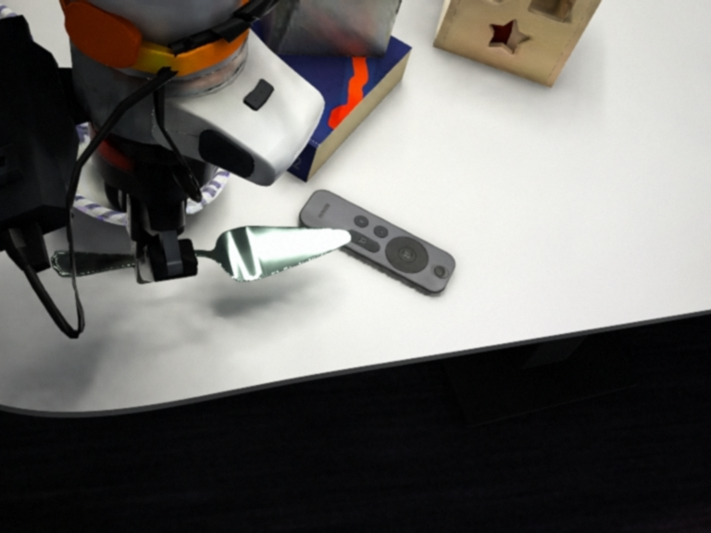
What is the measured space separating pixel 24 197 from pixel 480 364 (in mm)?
1276

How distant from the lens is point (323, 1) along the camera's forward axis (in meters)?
0.717

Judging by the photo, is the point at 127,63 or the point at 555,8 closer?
the point at 127,63

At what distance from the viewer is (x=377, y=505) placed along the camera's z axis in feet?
4.564

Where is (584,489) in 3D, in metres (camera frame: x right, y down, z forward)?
(0.423, 0.413, 1.498)

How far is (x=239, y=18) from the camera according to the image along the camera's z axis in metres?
0.384

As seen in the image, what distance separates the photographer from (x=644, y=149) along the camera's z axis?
872 millimetres

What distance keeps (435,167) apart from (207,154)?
1.313 ft

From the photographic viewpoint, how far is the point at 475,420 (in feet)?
4.936

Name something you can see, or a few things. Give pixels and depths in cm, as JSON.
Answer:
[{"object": "remote", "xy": [383, 239], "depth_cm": 71.0}, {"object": "metal utensil", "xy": [274, 256], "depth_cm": 62.0}]

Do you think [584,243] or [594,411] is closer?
[584,243]

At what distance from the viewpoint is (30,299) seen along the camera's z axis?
0.610m

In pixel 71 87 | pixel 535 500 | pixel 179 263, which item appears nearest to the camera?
pixel 71 87

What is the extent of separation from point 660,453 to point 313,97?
4.512ft

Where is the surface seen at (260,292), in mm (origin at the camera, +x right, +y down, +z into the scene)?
(-77, 21, 659)

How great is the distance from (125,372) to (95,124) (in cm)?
22.0

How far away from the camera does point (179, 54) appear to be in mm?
369

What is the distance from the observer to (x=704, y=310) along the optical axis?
2.492 feet
